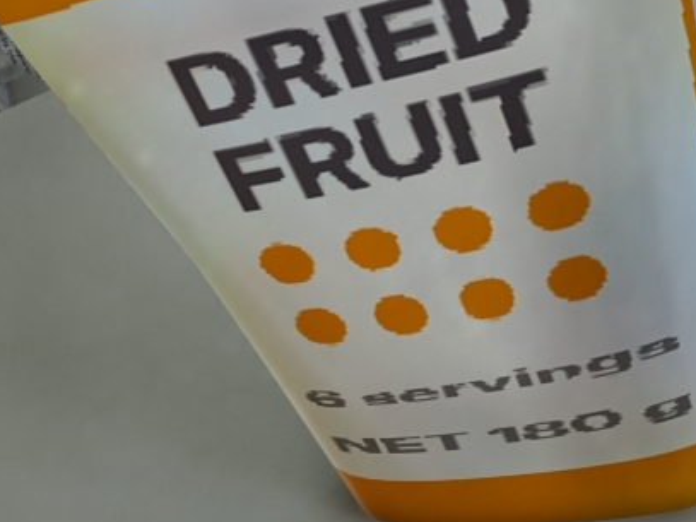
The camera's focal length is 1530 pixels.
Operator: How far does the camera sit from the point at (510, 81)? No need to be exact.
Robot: 32cm
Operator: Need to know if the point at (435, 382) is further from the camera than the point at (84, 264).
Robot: no
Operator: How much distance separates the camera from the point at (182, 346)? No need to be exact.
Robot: 54cm
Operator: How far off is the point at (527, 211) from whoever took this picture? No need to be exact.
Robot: 34cm
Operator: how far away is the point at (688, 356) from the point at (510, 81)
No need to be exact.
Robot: 9cm
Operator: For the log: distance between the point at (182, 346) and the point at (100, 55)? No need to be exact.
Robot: 21cm
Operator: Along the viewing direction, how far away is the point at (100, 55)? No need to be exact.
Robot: 34cm
